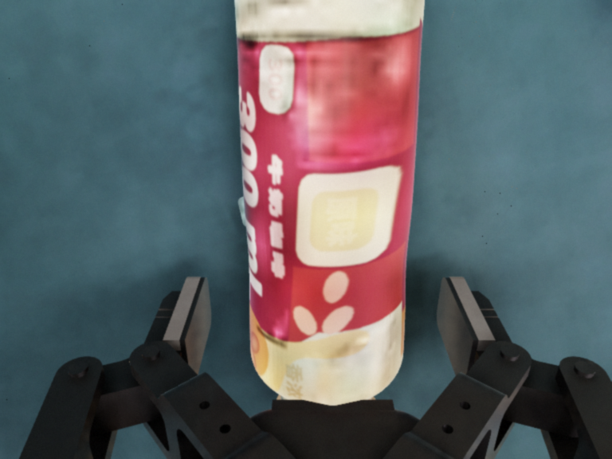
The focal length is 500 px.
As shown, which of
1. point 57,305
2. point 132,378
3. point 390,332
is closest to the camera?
point 132,378

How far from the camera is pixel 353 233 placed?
0.14 meters

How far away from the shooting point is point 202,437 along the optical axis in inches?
4.37

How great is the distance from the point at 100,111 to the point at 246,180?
0.240 feet

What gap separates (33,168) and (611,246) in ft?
0.76

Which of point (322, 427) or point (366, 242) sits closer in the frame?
point (322, 427)

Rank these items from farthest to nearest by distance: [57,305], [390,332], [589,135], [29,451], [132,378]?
1. [57,305]
2. [589,135]
3. [390,332]
4. [132,378]
5. [29,451]

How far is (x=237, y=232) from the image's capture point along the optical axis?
203mm

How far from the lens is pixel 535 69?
18.4 cm

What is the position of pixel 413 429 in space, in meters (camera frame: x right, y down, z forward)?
(0.024, 0.045, 0.113)

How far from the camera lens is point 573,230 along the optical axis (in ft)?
0.66

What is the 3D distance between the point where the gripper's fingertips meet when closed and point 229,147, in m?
0.07

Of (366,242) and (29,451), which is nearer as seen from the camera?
(29,451)

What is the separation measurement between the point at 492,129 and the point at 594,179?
0.05 metres

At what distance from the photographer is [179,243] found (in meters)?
0.20

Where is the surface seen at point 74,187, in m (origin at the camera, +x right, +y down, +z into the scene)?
(-0.091, -0.016, 0.198)

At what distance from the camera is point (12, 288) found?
8.32 inches

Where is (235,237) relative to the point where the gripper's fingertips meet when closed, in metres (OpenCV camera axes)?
(-0.035, -0.019, 0.012)

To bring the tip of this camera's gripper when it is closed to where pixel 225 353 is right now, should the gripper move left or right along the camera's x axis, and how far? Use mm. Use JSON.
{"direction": "left", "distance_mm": 42}

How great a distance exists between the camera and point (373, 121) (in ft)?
0.45

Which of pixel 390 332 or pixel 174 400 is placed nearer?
pixel 174 400

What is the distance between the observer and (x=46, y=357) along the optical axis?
221mm

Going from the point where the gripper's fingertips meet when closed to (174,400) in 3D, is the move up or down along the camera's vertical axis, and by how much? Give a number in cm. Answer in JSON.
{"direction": "down", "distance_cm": 1.9}

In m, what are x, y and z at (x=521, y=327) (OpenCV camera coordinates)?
(0.092, 0.042, 0.216)

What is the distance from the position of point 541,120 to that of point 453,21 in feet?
0.17

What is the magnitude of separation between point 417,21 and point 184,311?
111 mm
